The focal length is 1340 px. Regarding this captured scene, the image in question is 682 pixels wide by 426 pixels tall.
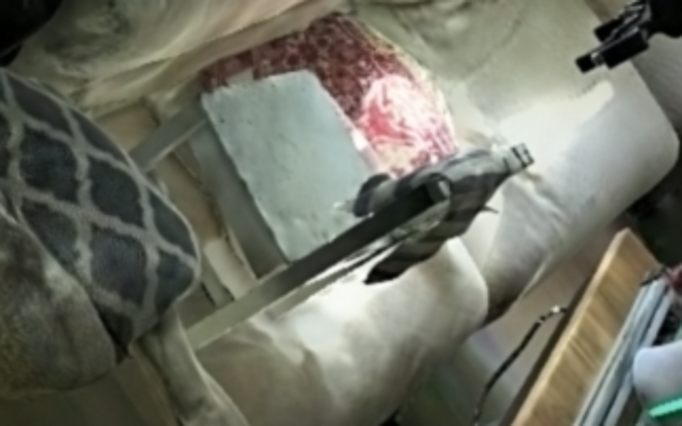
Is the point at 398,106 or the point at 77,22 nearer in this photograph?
the point at 77,22

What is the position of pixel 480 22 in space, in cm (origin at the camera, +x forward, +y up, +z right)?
(288.7, 40.5, 29.5)

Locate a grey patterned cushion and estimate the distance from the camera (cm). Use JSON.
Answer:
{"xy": [43, 176], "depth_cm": 156.8}

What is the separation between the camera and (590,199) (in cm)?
280.4

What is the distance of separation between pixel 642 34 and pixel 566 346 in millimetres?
488

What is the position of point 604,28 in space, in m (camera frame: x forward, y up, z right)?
(1.840, 0.248, 0.354)

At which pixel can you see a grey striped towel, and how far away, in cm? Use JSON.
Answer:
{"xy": [499, 165], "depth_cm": 172.7}

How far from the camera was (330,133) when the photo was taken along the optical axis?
1933mm

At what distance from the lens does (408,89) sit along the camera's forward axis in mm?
2291

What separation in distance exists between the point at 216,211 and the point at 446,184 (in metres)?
0.559

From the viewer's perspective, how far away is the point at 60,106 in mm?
1670

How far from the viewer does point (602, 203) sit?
9.307ft

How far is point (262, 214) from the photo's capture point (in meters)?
1.747

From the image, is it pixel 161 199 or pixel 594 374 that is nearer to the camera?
pixel 161 199

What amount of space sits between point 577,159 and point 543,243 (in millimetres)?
243

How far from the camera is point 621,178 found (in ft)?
9.631

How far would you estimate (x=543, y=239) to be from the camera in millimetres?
2684

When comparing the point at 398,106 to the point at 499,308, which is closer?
the point at 398,106

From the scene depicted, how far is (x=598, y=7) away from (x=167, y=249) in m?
1.916
